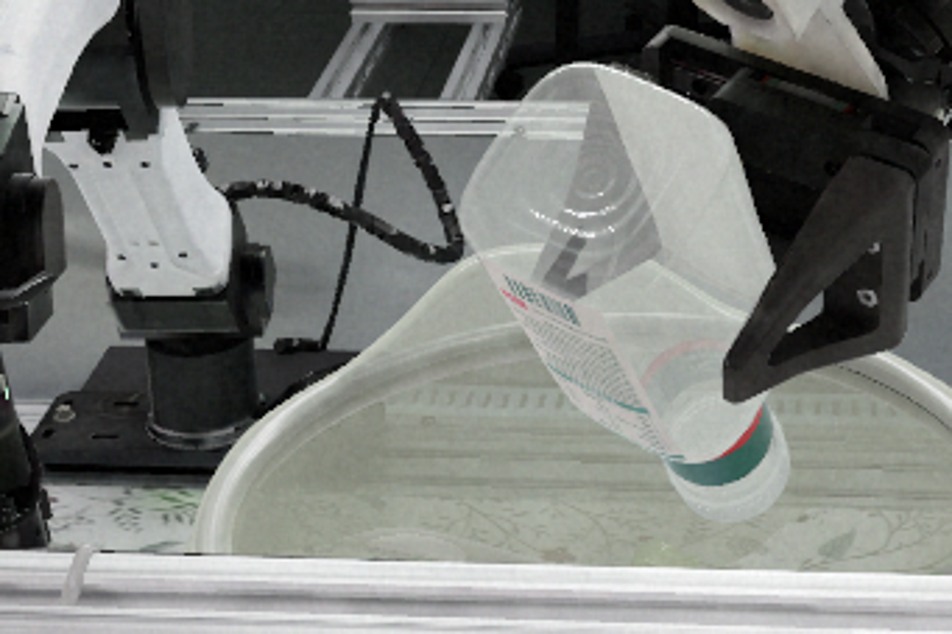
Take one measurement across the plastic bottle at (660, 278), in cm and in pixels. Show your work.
Physical span ≈ 7.3 cm
Edge pixels: (541, 355), (757, 217)
Span in the image = √((757 - 541)² + (355 - 217)²) = 256 px
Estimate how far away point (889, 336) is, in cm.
68.6
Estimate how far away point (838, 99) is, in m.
0.689
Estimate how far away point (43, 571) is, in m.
0.430
